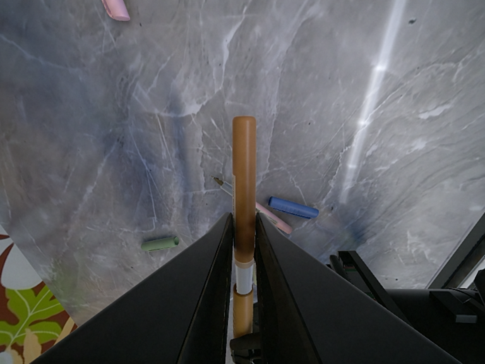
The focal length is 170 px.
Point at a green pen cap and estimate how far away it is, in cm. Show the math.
Position in the image: (165, 242)
Edges: (140, 247), (178, 241)
Span in pixels = √((178 − 140)² + (247 − 241)²) = 38 px
Real span ≈ 5.9 cm
Depth = focal length × real span / span in pixels = 170 × 5.9 / 38 = 26.4 cm
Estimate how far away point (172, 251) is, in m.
0.276
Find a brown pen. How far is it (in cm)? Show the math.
Position in the image: (240, 208)
Edges: (232, 205), (255, 205)
Span in pixels = 255 − 232 = 23 px
Real span ≈ 1.1 cm
Depth = focal length × real span / span in pixels = 170 × 1.1 / 23 = 8.1 cm
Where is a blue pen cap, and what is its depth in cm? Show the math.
Position in the image: (302, 213)
Edges: (269, 201), (317, 215)
Span in pixels = √((317 − 269)² + (215 − 201)²) = 50 px
Real span ≈ 6.0 cm
Depth = focal length × real span / span in pixels = 170 × 6.0 / 50 = 20.4 cm
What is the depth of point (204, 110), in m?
0.179
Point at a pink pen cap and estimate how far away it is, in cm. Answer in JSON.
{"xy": [114, 10], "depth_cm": 14.0}
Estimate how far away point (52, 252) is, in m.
0.312
